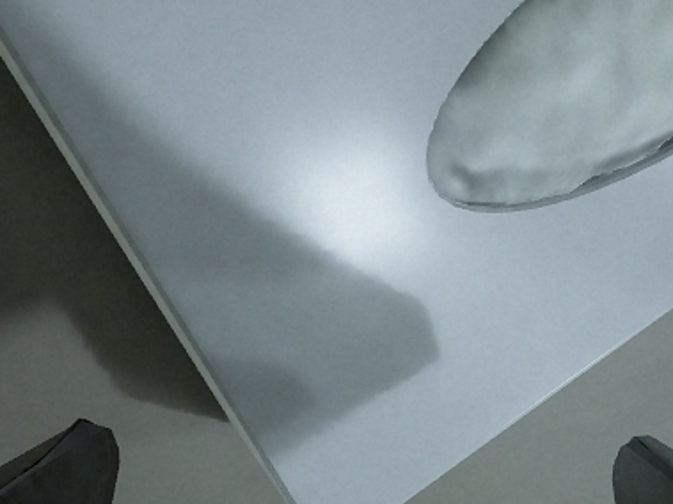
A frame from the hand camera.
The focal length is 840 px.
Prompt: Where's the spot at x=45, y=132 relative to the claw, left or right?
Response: Left

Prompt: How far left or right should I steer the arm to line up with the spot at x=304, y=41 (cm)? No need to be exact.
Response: 1 cm to the left

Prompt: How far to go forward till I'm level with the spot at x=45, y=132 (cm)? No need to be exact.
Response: Approx. 7 cm

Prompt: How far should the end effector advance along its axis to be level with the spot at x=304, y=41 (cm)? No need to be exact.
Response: Approx. 4 cm

